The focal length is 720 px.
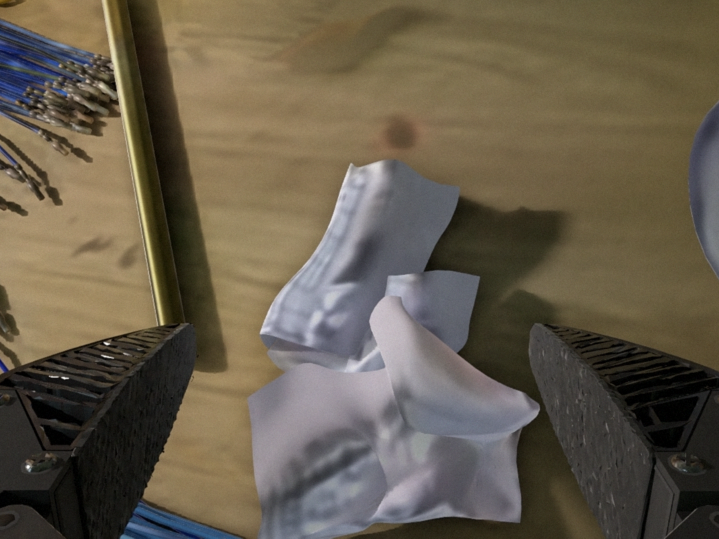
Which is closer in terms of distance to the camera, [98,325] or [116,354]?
[116,354]

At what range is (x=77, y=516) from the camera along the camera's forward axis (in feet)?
0.385

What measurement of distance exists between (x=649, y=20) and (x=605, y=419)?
0.570 feet

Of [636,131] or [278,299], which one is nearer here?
[278,299]

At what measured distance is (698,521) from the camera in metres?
0.100

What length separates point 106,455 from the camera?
5.00 inches

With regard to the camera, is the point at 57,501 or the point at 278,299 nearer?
the point at 57,501

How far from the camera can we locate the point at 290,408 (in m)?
0.202

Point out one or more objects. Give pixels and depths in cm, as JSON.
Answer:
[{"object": "crumpled white paper", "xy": [436, 465], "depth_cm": 20.2}]

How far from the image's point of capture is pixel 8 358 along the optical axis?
0.237 meters

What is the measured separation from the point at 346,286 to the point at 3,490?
0.390ft

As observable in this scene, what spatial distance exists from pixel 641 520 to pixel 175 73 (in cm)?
21.3

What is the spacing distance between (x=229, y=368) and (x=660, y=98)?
0.170 m

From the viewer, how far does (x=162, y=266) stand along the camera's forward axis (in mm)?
233

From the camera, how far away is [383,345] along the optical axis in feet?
0.651

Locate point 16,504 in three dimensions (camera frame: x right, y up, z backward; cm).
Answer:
(-4.9, -3.4, -10.4)

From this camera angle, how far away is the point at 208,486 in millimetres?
221

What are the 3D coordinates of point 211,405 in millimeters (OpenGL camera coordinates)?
(-47, -43, -228)
